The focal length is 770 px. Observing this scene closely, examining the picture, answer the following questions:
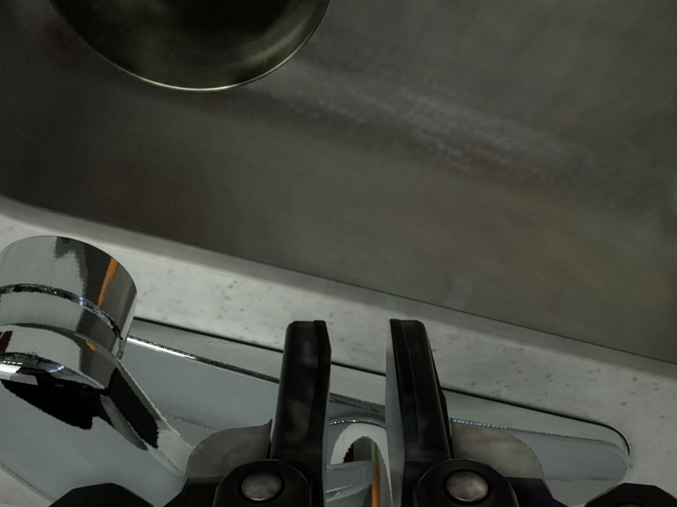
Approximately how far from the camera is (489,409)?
0.327 meters

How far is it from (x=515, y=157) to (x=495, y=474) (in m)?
0.340

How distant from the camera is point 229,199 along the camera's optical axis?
33.2cm

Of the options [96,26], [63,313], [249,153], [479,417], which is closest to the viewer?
[63,313]

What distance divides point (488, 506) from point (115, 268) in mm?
64

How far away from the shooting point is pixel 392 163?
394 mm

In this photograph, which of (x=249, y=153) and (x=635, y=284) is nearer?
(x=249, y=153)

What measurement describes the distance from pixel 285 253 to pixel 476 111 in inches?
6.00

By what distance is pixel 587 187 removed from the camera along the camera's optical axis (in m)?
0.425

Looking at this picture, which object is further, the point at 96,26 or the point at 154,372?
the point at 154,372

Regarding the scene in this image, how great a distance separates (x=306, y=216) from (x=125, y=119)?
96 millimetres

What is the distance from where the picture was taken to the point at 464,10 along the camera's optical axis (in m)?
0.374

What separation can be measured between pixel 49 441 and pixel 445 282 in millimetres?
244

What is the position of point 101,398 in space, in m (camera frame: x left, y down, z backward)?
(0.032, 0.020, -0.104)

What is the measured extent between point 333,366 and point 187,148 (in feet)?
0.398

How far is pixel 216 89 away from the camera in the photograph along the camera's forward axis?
247 mm

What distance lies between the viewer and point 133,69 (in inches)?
9.60

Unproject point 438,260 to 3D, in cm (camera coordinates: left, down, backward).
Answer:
(-4.5, 0.3, -34.5)

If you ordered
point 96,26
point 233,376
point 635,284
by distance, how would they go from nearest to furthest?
1. point 96,26
2. point 233,376
3. point 635,284

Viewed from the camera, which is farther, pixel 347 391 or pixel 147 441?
pixel 347 391

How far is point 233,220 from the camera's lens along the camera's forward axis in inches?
12.68

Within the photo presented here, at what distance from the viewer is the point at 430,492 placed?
0.304 ft

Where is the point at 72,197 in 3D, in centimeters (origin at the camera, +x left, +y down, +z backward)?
(10.5, -2.2, -30.2)
